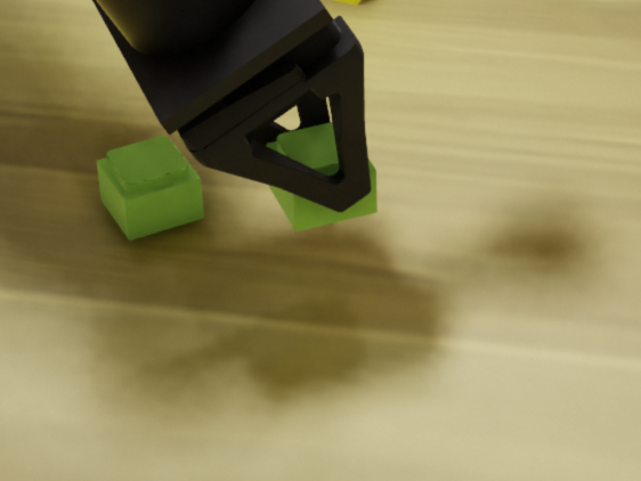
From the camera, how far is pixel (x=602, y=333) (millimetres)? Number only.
831
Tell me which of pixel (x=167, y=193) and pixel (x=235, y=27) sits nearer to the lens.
pixel (x=235, y=27)
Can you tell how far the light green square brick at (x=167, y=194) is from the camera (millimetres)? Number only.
886
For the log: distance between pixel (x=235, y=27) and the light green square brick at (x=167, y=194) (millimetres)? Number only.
147
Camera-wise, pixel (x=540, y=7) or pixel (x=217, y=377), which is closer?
pixel (x=217, y=377)
